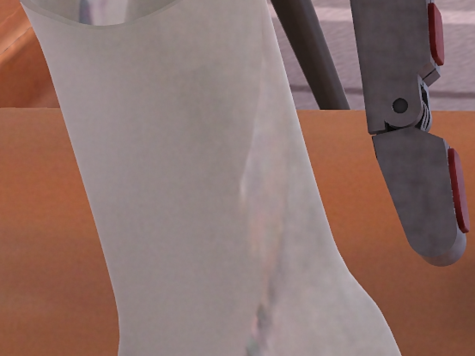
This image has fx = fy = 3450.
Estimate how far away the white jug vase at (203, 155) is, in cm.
118.6
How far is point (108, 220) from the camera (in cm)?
118.7
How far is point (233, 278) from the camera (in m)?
1.18
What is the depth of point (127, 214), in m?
1.18
